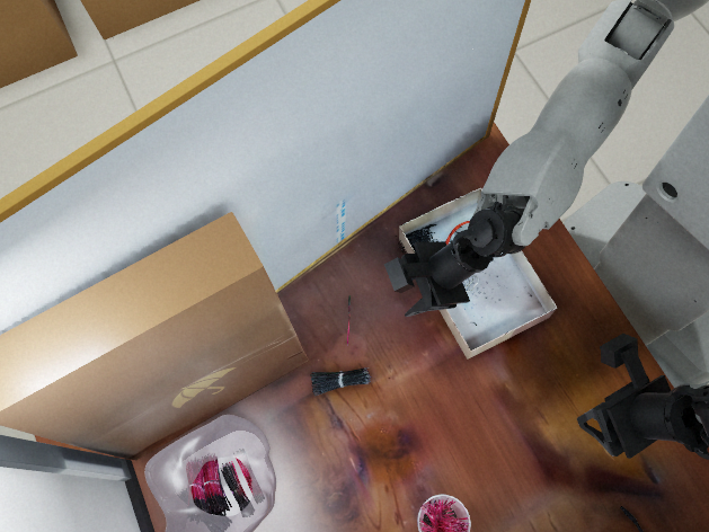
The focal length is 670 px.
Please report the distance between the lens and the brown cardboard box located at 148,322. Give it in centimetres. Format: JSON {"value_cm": 69.2}
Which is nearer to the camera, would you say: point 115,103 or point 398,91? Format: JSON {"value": "point 398,91"}
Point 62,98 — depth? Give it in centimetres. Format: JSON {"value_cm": 224.0}
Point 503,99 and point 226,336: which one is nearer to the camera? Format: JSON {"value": "point 226,336"}
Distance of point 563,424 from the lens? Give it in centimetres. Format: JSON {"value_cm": 106.5}
